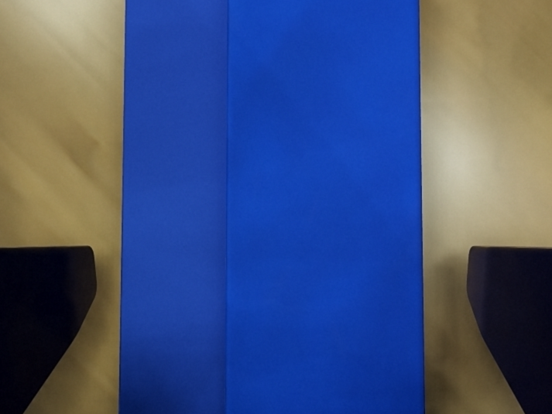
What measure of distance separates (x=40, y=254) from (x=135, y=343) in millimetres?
27

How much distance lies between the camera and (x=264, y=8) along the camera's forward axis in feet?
0.44

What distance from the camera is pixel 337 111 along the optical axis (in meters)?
0.13

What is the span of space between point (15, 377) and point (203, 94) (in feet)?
0.20

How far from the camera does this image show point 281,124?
0.438 feet

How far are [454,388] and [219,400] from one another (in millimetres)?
59

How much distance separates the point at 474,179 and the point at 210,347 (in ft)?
0.24

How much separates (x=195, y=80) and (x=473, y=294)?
2.73 inches

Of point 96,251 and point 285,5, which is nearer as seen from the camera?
point 285,5

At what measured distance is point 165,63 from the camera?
0.14 meters

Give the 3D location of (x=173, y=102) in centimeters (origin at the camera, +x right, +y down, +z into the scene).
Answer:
(-2.0, -2.1, 13.6)

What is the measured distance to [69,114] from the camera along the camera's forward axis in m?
0.17

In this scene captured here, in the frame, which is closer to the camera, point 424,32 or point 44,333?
point 44,333

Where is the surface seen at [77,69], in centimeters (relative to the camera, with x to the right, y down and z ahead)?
(-4.8, -3.3, 16.9)

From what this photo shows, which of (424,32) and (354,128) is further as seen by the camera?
(424,32)

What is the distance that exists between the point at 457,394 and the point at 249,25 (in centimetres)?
9.5

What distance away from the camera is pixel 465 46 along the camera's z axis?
0.540ft

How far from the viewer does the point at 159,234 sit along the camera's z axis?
5.30 inches

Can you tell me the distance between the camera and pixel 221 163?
0.14m

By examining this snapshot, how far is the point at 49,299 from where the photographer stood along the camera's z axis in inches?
4.80

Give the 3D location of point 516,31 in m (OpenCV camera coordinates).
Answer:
(0.058, -0.043, 0.164)
